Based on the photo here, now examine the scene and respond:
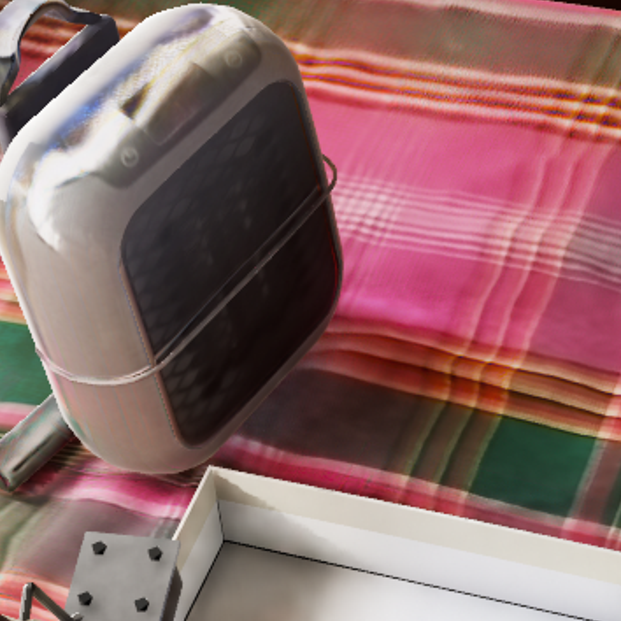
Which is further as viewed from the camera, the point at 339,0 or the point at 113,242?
the point at 339,0

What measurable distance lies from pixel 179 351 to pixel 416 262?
0.140 meters

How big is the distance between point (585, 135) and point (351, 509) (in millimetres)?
233

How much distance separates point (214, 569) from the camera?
3.100 feet

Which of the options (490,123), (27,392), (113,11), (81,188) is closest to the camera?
(81,188)

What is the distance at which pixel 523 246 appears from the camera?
1046 mm

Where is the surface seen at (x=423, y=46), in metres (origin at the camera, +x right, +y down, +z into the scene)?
(0.045, -0.106, 1.135)

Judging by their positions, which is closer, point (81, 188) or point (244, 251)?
point (81, 188)

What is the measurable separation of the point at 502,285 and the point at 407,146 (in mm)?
88

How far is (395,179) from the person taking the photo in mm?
1080

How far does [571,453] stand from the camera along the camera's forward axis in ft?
3.185

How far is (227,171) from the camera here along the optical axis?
93.3 centimetres

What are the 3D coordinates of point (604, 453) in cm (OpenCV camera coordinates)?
(10.1, 4.9, 96.9)

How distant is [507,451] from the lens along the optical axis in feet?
3.196

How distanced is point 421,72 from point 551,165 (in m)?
0.078

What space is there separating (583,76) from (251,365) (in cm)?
21.8

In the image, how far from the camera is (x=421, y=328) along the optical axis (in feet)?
3.342

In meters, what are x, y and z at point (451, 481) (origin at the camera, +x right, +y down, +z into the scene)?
(0.048, 0.059, 0.966)

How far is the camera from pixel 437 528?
91.0cm

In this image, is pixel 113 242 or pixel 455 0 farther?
pixel 455 0

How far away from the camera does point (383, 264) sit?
104.7 cm

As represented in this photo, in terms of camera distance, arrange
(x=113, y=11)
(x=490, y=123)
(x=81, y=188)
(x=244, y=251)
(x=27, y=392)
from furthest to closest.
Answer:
(x=113, y=11) → (x=490, y=123) → (x=27, y=392) → (x=244, y=251) → (x=81, y=188)

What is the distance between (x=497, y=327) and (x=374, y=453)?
7.4 cm
